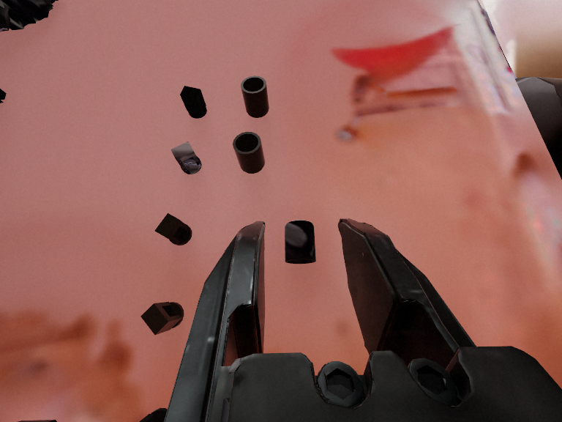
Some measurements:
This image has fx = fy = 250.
Prompt: Need depth of the glossy black cylinder @ <297, 254> from the camera. Use inches. Answer in JSON.
Response: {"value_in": 4.5}

Prompt: which is nearer, the black hollow cylinder @ <260, 108> or the dark hollow cylinder @ <246, 153>
Answer in JSON.
Response: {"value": "dark hollow cylinder"}

Prompt: please estimate depth for pixel <180, 232>
Use inches. Answer in JSON.
Response: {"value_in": 5.1}

Prompt: How far back from the lens is the black block @ <196, 103>? Use inches. Answer in JSON.
Response: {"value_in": 5.8}

Prompt: Okay, how far behind pixel <357, 304> does the dark block @ <173, 228> sit? Use inches. Answer in JSON.
Response: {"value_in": 1.3}

